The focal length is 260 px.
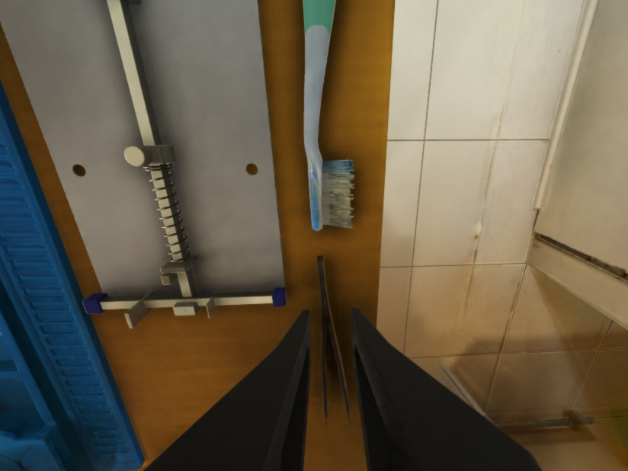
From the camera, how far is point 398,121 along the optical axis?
75.1cm

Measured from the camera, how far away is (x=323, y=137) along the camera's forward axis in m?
0.099

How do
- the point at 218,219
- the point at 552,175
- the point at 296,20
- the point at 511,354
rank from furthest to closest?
1. the point at 511,354
2. the point at 552,175
3. the point at 218,219
4. the point at 296,20

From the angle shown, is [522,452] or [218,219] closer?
[522,452]

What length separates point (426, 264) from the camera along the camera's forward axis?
910 mm

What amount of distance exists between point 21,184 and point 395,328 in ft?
3.559

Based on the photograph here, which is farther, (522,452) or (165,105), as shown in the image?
(165,105)

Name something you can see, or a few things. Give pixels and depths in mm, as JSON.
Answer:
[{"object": "circuit board holder", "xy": [191, 217], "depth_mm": 112}, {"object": "tweezers", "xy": [323, 299], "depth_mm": 115}, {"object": "toothbrush", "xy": [327, 206], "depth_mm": 97}]

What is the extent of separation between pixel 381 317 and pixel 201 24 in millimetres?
1040

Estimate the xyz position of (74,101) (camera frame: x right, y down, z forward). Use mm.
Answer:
(-82, -47, 99)

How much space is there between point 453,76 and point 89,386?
92.9 centimetres

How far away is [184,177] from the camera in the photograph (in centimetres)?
10.6

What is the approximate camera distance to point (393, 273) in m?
0.929

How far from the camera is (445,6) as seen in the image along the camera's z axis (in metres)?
0.647

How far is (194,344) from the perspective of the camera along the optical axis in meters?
0.137

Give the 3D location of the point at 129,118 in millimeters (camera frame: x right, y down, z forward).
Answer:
(-64, -42, 100)

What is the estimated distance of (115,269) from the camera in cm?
12.2

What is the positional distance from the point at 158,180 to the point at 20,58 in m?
0.056
